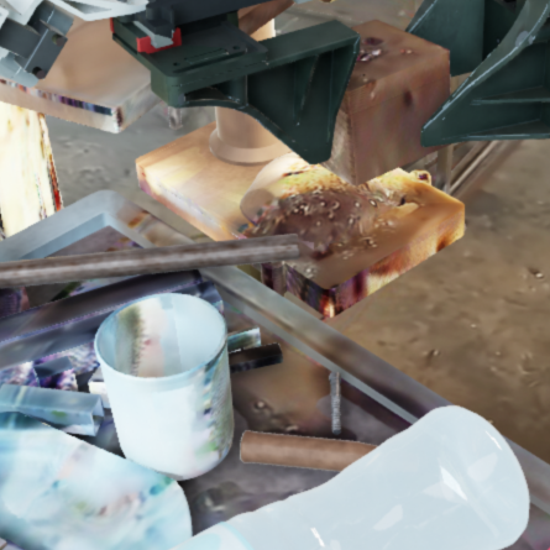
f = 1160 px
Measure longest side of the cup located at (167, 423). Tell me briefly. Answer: It comes to about 0.105 m.
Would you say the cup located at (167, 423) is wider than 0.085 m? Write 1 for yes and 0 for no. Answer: 0
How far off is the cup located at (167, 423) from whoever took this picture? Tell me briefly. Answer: 0.626 m from the camera.
